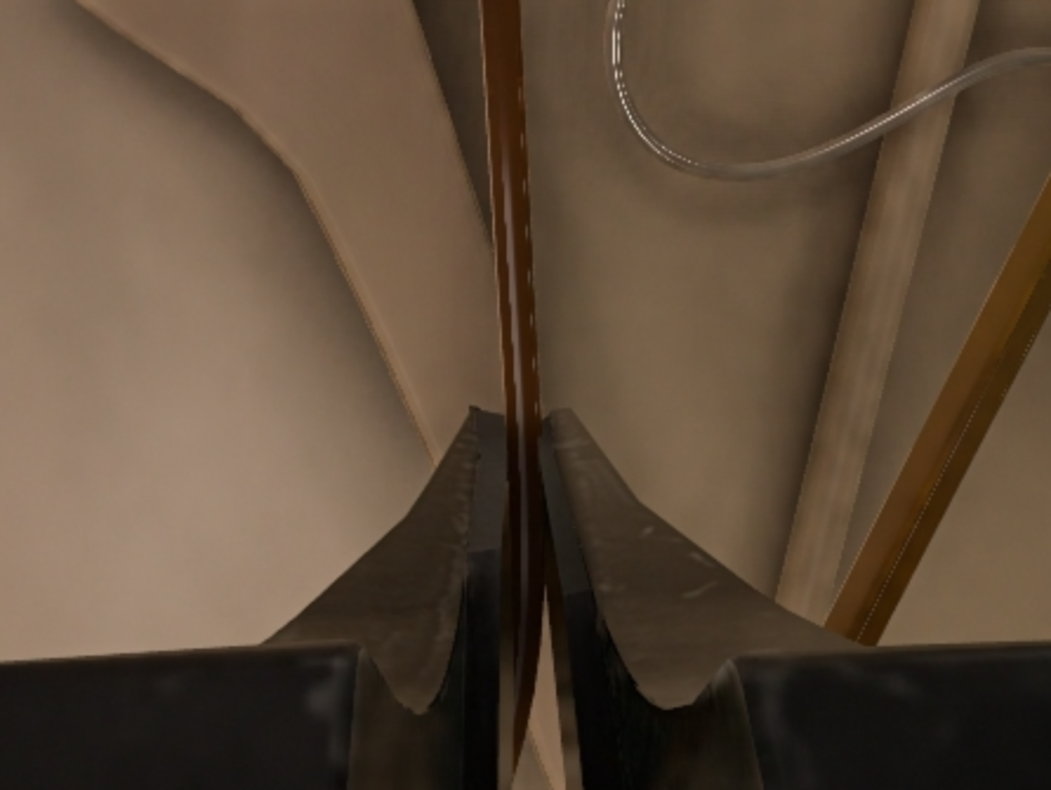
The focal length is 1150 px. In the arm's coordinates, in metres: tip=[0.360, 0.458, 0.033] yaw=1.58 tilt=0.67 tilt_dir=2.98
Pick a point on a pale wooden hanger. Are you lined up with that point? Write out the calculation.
Pale wooden hanger: at (969, 76)
Going straight down, the gripper lands at: (489, 348)
Gap right in the image ≈ 0.072 m
Gap up in the image ≈ 0.035 m
Image right, in the arm's axes = (cos(yaw), sin(yaw)) = (cos(1.58), sin(1.58)) = (-0.009, 1.000)
Image up, in the arm's axes = (-sin(yaw), cos(yaw)) = (-1.000, -0.009)
Move = gap right × image right + gap up × image up = 0.072 × (-0.009, 1.000) + 0.035 × (-1.000, -0.009) = (-0.036, 0.072) m
Target = tip + move = (0.360, 0.458) + (-0.036, 0.072) = (0.324, 0.530) m
Length of the move = √((-0.036)² + 0.072²) = 0.080 m
Lined up (within 0.02 m)? 0.080 ≥ 0.02, so no
